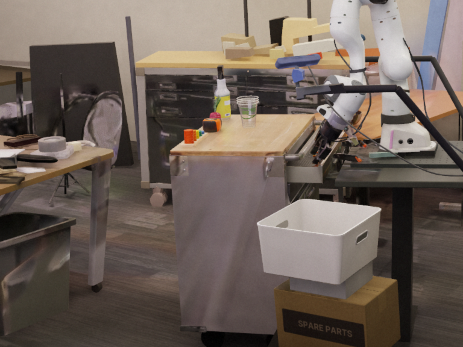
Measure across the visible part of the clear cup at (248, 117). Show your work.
True size ≈ 10.6 cm
Edges: (247, 104), (250, 128)
Apparent size = √((250 - 247)² + (128 - 104)²) = 24 px
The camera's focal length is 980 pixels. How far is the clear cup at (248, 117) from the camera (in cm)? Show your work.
Distance = focal length × true size / apparent size = 980 × 10.6 / 24 = 432.8 cm
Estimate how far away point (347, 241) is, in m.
2.612
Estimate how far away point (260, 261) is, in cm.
384.2
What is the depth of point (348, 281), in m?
2.676
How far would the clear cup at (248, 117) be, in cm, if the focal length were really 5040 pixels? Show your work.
Distance = focal length × true size / apparent size = 5040 × 10.6 / 24 = 2226.0 cm
